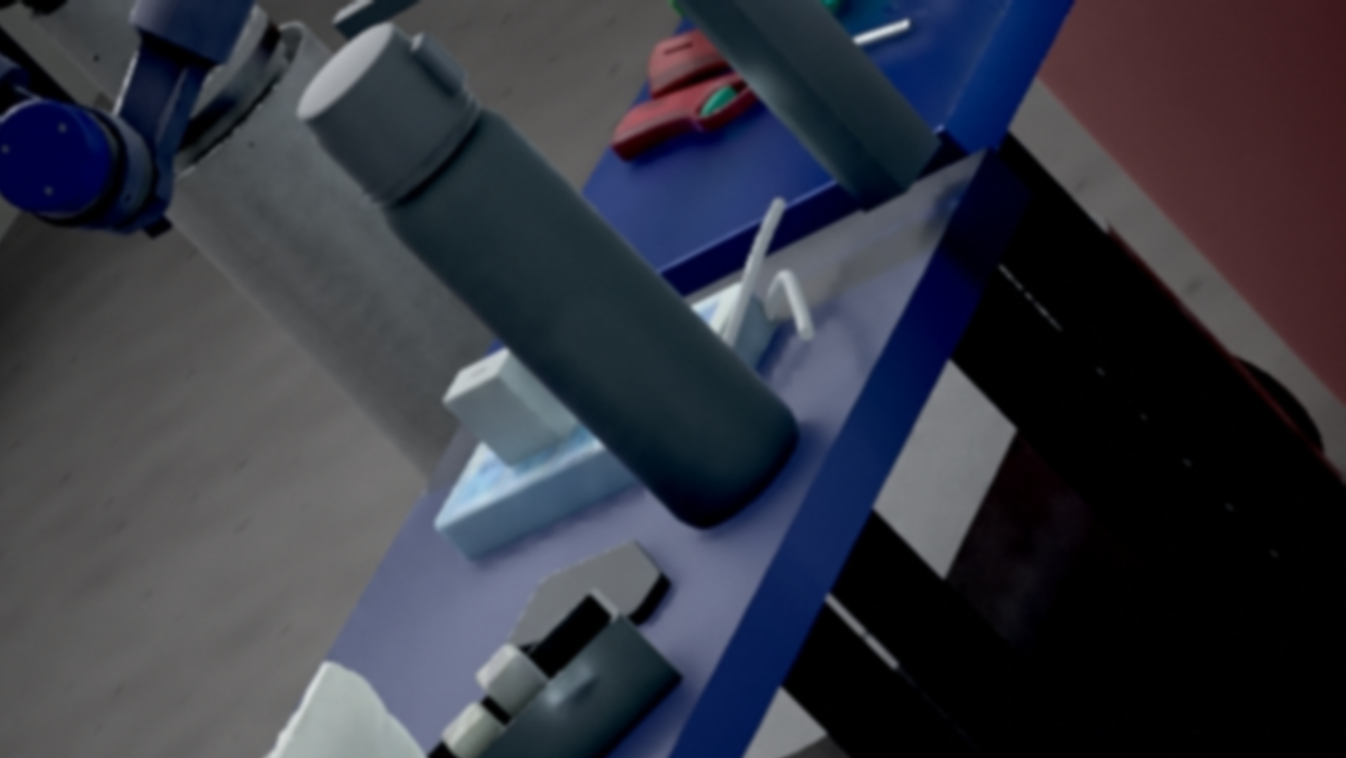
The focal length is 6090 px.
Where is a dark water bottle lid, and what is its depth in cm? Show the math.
Pixel: (365, 121)
Opposite edges: (334, 163), (446, 51)
Apparent span = √((446 - 334)² + (163 - 51)²) = 158 px
True span ≈ 8.1 cm
Depth = focal length × true span / apparent span = 6090 × 8.1 / 158 = 312.2 cm
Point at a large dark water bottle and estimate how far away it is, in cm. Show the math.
Pixel: (559, 261)
Opposite edges: (440, 167), (763, 490)
Apparent span = √((763 - 440)² + (490 - 167)²) = 457 px
True span ≈ 24.4 cm
Depth = focal length × true span / apparent span = 6090 × 24.4 / 457 = 325.2 cm
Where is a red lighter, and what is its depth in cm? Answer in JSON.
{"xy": [722, 92], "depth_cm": 359.1}
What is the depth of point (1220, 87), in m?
4.343
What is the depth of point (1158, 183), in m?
4.433
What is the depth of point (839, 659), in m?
3.568
